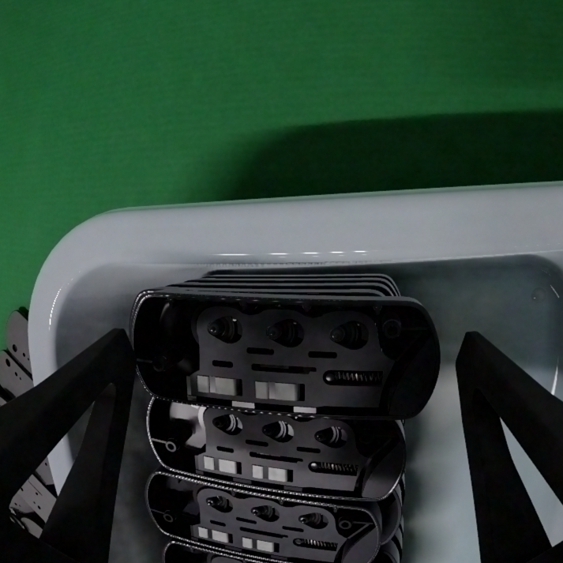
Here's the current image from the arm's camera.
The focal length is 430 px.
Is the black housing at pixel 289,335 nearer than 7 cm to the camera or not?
no
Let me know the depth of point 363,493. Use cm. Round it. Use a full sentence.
Point 363,493 lies at roughly 12 cm from the camera.
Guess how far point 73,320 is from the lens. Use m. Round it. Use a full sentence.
Along the camera's viewing axis, point 73,320 is 0.13 m out.
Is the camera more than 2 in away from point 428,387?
yes
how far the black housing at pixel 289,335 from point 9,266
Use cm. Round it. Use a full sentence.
The Euclidean distance from the black housing at pixel 289,335 to point 9,266 measures 21 cm.
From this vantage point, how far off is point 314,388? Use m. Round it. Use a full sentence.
Along the camera's viewing axis, point 314,388 is 0.11 m out.
